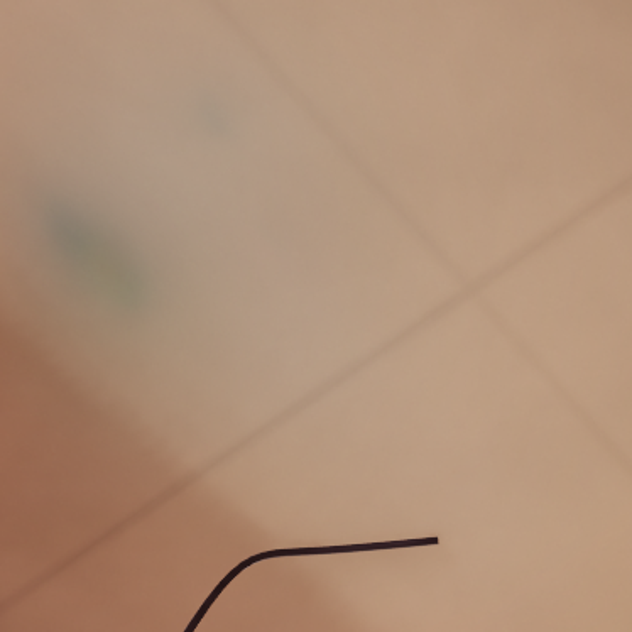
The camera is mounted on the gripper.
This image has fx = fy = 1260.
The point at (x=122, y=624) sits 90.8cm from the camera.
Seen from the camera, the point at (x=583, y=252) lies at a depth of 76.5cm.
The range from the camera to the point at (x=164, y=75) is 69.5cm.
Along the camera's viewing axis, the point at (x=254, y=485) is 84.7cm out.
In camera coordinates, the point at (x=468, y=615) has a depth of 91.6cm.
